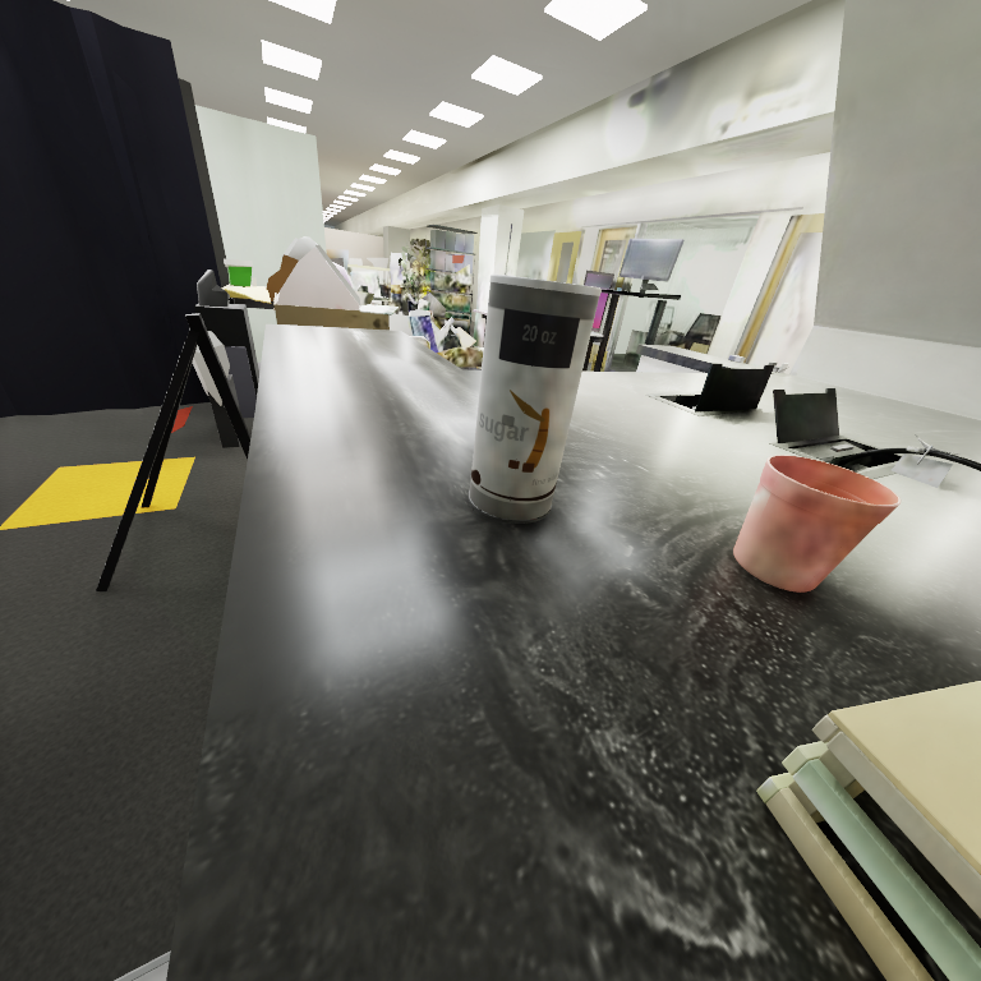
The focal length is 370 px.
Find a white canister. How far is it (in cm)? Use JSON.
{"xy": [537, 349], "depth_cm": 24.5}
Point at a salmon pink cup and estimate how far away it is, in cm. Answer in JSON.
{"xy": [805, 526], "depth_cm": 24.9}
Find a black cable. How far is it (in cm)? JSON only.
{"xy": [907, 464], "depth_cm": 53.4}
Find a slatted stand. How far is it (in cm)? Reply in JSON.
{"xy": [908, 782], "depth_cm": 11.2}
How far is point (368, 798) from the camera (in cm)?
14.2
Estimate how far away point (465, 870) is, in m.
0.128
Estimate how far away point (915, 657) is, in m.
0.235
